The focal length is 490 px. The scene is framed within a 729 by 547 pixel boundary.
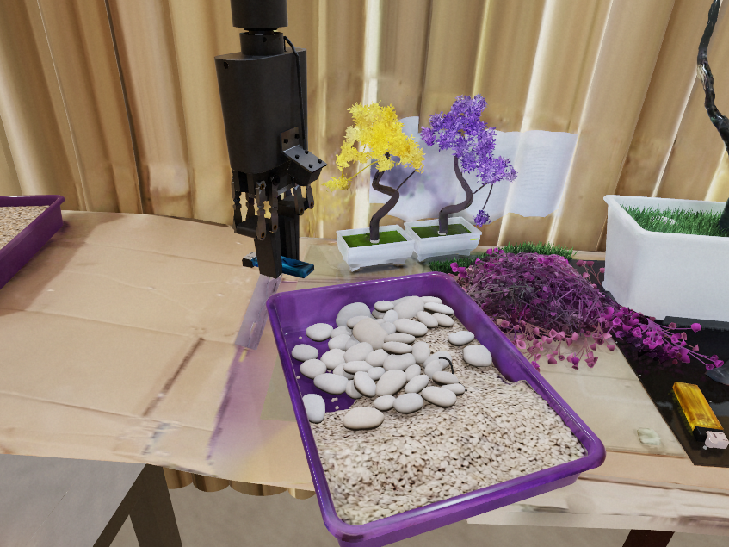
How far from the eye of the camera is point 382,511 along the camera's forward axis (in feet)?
1.156

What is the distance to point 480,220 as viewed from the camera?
72.5 cm

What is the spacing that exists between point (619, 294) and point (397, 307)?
0.298 m

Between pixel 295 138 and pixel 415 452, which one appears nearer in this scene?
pixel 415 452

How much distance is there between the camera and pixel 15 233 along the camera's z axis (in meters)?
0.693

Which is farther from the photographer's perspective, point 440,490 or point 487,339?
point 487,339

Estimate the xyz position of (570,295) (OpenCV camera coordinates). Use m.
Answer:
(0.258, 0.028, 0.628)

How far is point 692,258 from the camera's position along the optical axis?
0.582 metres

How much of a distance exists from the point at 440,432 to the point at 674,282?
38.4 centimetres

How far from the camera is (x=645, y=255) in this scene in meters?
0.587

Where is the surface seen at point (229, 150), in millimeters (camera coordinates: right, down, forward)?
(-121, -110, 441)

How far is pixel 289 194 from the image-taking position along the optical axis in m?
0.548

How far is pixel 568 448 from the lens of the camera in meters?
0.405

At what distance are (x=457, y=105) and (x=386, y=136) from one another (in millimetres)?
106

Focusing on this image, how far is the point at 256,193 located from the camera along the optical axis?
452 mm

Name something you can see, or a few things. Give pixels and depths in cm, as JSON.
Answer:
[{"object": "purple tray", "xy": [292, 316], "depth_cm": 57.3}]

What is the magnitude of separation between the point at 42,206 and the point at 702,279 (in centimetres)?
95.1

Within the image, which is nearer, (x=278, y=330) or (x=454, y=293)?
(x=278, y=330)
